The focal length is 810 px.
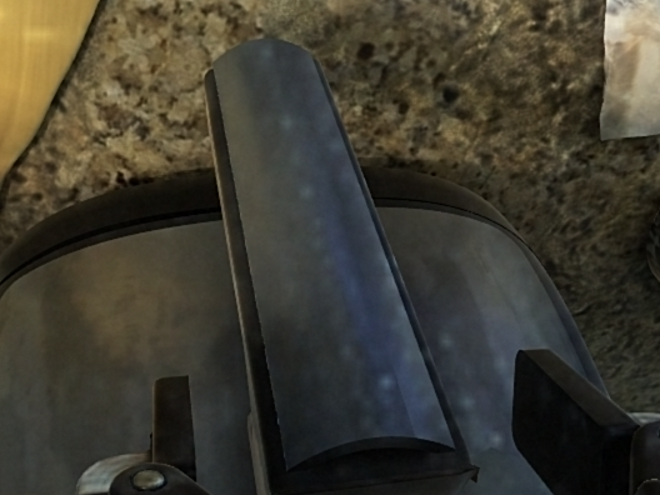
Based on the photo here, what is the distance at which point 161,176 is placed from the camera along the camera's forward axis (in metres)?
0.34

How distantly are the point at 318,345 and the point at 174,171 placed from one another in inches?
7.78

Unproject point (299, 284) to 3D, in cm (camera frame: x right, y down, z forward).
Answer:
(-0.7, 0.8, 16.9)

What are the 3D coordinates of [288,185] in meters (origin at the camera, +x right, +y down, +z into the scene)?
(-0.010, -0.015, 0.193)

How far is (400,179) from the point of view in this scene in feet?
1.09

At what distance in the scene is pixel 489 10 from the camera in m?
0.33

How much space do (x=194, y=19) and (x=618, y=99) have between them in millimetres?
173

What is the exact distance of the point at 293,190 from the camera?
19.2 centimetres

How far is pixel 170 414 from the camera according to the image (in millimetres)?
138

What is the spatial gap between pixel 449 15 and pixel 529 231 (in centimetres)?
11.8

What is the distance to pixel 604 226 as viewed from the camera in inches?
15.80

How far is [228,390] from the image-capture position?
22.3 centimetres

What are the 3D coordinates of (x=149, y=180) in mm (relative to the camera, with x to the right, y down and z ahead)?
(-76, -28, 337)

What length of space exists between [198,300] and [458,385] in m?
0.08

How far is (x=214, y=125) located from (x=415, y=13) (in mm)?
126

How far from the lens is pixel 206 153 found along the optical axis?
1.099 feet

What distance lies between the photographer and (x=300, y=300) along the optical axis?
0.17 metres
